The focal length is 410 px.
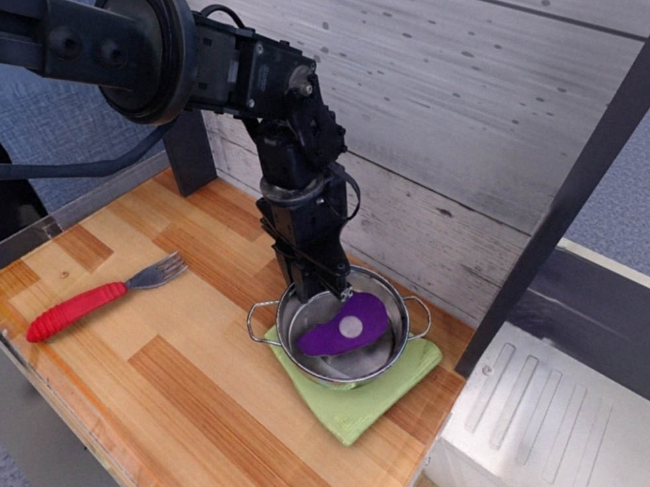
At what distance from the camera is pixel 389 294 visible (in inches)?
12.19

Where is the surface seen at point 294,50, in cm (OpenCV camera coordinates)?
(-1.4, -8.9, 19.0)

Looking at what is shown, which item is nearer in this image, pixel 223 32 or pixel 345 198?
pixel 223 32

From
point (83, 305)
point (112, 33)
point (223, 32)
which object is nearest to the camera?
point (112, 33)

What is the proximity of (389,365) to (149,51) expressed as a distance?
0.219m

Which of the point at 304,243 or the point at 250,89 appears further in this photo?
the point at 304,243

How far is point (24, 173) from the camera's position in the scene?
14.0 cm

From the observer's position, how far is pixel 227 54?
0.546 ft

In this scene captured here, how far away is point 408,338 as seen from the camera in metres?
0.284

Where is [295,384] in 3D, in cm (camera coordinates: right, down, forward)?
(-2.2, 10.3, 30.0)

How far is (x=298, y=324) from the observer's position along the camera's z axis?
0.319 metres

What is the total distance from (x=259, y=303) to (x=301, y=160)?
0.390 feet

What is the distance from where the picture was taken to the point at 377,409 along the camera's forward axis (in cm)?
28.6

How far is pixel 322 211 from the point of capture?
0.264 metres

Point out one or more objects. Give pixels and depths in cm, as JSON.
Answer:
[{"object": "fork", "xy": [58, 317], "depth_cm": 32.8}, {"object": "purple toy eggplant", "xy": [352, 328], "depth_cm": 29.7}]

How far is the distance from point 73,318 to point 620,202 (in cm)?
135.5

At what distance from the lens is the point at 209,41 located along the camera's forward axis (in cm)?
15.7

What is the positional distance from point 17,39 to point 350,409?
26.5cm
